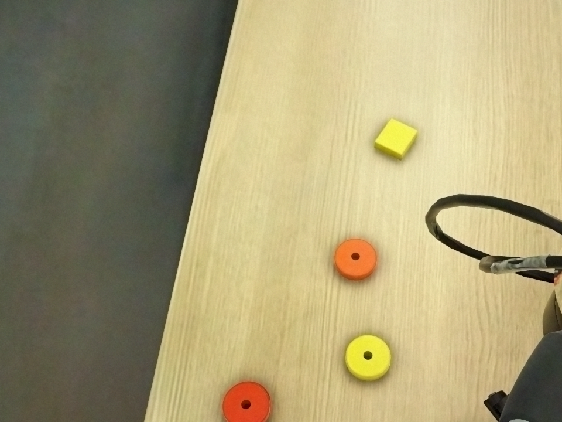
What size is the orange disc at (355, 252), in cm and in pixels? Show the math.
Actual size ≈ 3.8 cm
Endpoints: (355, 238), (355, 280)
Size in pixels = 280 − 238 = 42 px
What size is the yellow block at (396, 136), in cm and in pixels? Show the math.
Actual size ≈ 3.3 cm
Endpoints: (388, 154), (403, 123)
Size in pixels = √((403 − 388)² + (154 − 123)²) = 34 px
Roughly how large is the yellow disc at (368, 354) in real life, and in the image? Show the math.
Actual size ≈ 3.7 cm
Endpoints: (368, 335), (368, 380)
Size in pixels = 380 − 335 = 45 px
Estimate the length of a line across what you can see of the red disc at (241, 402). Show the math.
Actual size ≈ 3.6 cm
Endpoints: (223, 402), (269, 402)
Size in pixels = 269 − 223 = 46 px
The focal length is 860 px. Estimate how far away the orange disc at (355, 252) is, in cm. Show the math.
Depth = focal length × actual size / size in pixels = 860 × 3.8 / 42 = 77.8 cm
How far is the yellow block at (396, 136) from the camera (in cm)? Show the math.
Depth = focal length × actual size / size in pixels = 860 × 3.3 / 34 = 83.5 cm
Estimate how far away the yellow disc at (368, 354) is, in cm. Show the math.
Depth = focal length × actual size / size in pixels = 860 × 3.7 / 45 = 70.7 cm
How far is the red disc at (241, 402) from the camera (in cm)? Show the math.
Depth = focal length × actual size / size in pixels = 860 × 3.6 / 46 = 67.3 cm
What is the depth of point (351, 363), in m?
0.695
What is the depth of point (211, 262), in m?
0.756
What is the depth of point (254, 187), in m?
0.794
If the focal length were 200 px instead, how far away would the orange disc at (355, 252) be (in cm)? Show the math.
Depth = focal length × actual size / size in pixels = 200 × 3.8 / 42 = 18.1 cm
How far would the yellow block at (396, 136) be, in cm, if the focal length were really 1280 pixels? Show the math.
Depth = focal length × actual size / size in pixels = 1280 × 3.3 / 34 = 124.2 cm
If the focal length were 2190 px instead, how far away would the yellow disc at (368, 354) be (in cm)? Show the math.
Depth = focal length × actual size / size in pixels = 2190 × 3.7 / 45 = 180.1 cm
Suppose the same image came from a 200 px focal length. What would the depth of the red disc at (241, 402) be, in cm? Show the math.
Depth = focal length × actual size / size in pixels = 200 × 3.6 / 46 = 15.7 cm
